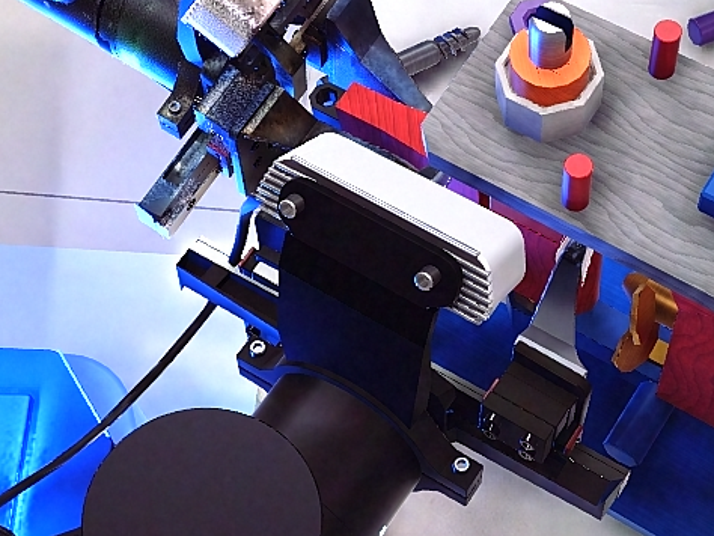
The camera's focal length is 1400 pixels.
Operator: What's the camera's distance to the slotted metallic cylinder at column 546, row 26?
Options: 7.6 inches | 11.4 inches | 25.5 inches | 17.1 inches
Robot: 17.1 inches
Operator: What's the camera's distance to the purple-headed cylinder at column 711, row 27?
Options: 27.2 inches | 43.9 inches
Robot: 27.2 inches
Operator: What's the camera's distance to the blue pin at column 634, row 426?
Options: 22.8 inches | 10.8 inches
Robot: 22.8 inches
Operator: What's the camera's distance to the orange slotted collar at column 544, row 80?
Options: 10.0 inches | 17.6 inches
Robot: 17.6 inches
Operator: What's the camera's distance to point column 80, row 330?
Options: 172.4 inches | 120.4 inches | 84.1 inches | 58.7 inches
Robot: 58.7 inches
